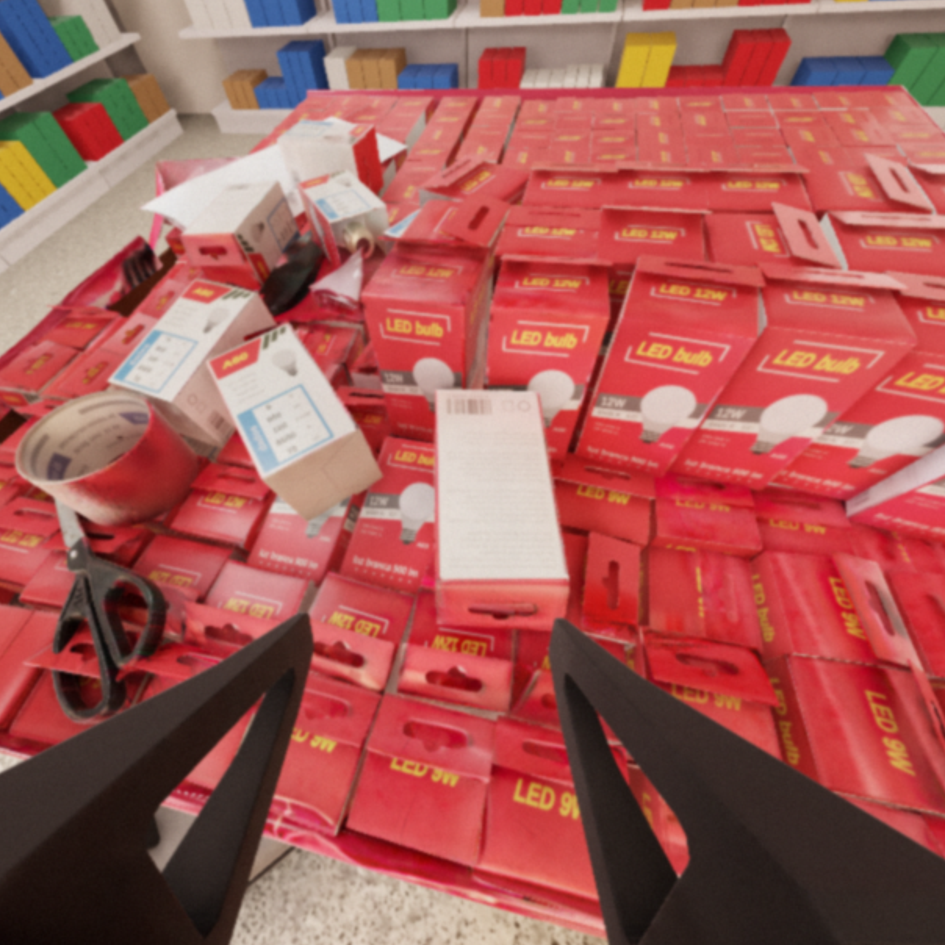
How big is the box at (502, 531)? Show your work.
Physical span ≈ 12.2 cm
Edges: (502, 391), (502, 627)
Apparent span = 627 - 391 = 236 px
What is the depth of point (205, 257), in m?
0.379
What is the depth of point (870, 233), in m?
0.213
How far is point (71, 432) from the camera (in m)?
0.267
